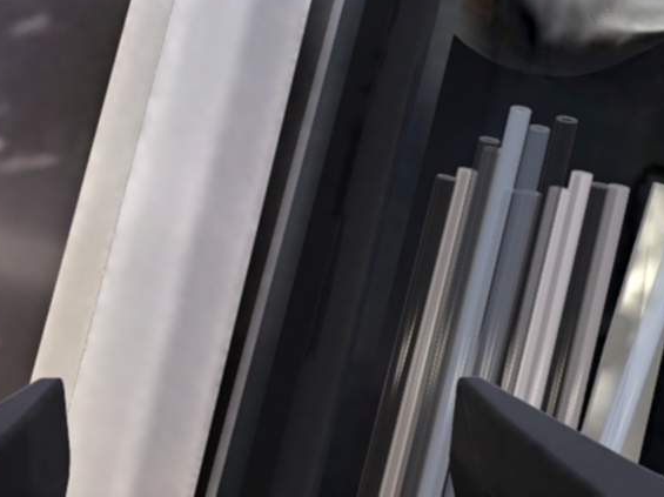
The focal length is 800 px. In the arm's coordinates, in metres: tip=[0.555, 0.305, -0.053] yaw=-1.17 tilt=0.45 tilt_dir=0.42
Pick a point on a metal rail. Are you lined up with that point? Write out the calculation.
Metal rail: pixel (263, 4)
Going straight down, the gripper lands at: (259, 364)
Gap right in the image ≈ 0.001 m
Gap up in the image ≈ 0.093 m
Image right, in the arm's axes = (cos(yaw), sin(yaw)) = (cos(-1.17), sin(-1.17)) = (0.390, -0.921)
Image up, in the arm's axes = (-sin(yaw), cos(yaw)) = (0.921, 0.390)
Move = gap right * image right + gap up * image up = 0.001 * (0.390, -0.921) + 0.093 * (0.921, 0.390) = (0.086, 0.035) m
New position = tip + move = (0.555, 0.305) + (0.086, 0.035) = (0.641, 0.340) m
Distance to move = sqrt(0.086^2 + 0.035^2) = 0.093 m
Lined up (within 0.02 m)? 0.093 >= 0.02, so no
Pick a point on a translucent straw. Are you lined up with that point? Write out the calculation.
Translucent straw: pixel (484, 273)
Going straight down, the gripper lands at: (259, 364)
Gap right in the image ≈ 0.066 m
Gap up in the image ≈ 0.013 m
Image right, in the arm's axes = (cos(yaw), sin(yaw)) = (cos(-1.17), sin(-1.17)) = (0.390, -0.921)
Image up, in the arm's axes = (-sin(yaw), cos(yaw)) = (0.921, 0.390)
Move = gap right * image right + gap up * image up = 0.066 * (0.390, -0.921) + 0.013 * (0.921, 0.390) = (0.038, -0.056) m
New position = tip + move = (0.555, 0.305) + (0.038, -0.056) = (0.593, 0.249) m
Distance to move = sqrt(0.038^2 + (-0.056)^2) = 0.068 m
Lined up (within 0.02 m)? 0.068 >= 0.02, so no
